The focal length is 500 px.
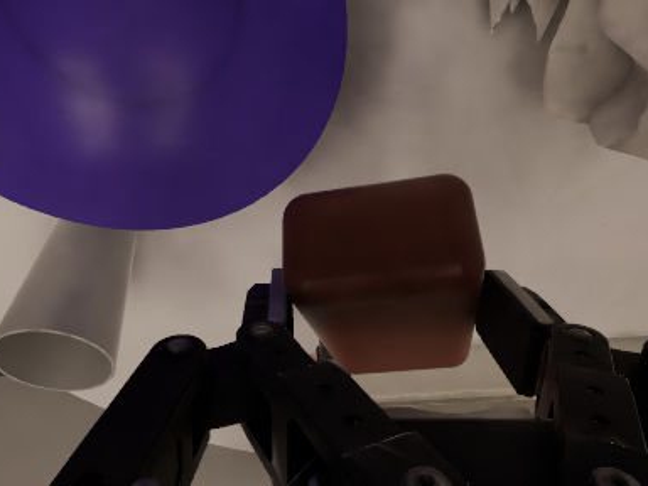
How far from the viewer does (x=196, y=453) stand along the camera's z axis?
10.7cm

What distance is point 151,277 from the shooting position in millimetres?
377

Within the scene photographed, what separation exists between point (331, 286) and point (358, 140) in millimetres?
182

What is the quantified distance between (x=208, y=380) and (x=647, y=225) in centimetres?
36.7

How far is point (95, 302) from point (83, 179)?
6.7 cm

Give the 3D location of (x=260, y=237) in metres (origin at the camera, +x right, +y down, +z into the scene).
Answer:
(-0.045, -0.004, 0.352)

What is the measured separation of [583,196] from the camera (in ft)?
1.129

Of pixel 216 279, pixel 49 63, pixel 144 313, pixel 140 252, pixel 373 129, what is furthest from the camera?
pixel 144 313

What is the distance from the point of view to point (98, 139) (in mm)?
262

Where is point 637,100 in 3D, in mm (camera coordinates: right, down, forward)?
(126, -57, 209)

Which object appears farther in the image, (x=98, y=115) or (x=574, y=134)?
(x=574, y=134)

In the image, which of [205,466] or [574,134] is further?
[205,466]

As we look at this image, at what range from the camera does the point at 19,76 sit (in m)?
0.240

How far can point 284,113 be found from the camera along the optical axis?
24.1cm

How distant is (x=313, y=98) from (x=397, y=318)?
11.9 centimetres

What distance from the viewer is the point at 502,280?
151mm

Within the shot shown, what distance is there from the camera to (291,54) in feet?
0.740
